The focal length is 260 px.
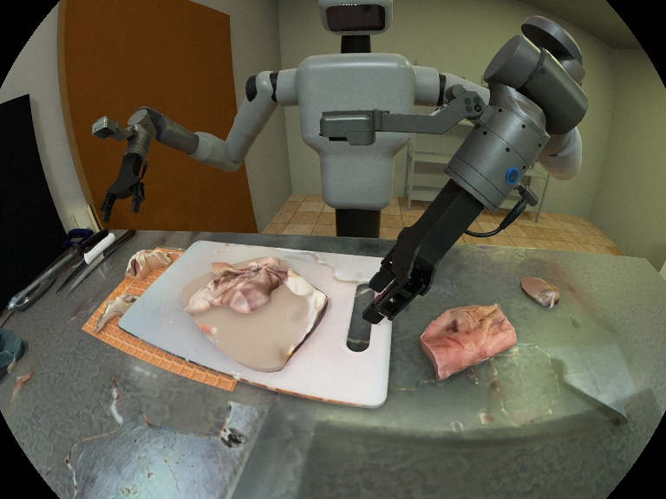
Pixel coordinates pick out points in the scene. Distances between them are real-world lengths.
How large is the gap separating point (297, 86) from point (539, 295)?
64.6 cm

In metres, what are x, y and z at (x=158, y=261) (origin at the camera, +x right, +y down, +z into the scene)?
(-0.388, 0.026, 0.474)

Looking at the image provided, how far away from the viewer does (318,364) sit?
0.955 feet

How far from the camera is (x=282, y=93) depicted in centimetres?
51.1

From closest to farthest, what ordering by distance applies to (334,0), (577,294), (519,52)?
(519,52), (334,0), (577,294)

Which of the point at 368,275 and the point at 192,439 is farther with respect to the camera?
the point at 368,275

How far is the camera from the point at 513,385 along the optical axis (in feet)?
0.786

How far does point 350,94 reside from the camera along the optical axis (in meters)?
0.458

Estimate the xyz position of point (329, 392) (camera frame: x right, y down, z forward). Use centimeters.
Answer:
(-0.4, 16.2, 25.7)

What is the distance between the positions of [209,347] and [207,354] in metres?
0.012

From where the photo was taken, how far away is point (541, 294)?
34.6 cm

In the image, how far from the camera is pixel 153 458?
0.170 m

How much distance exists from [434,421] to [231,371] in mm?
250

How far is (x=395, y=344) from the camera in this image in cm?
32.2

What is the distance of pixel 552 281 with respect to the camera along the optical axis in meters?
0.389

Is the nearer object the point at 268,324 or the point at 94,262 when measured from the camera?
the point at 268,324

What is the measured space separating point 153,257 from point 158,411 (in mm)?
349
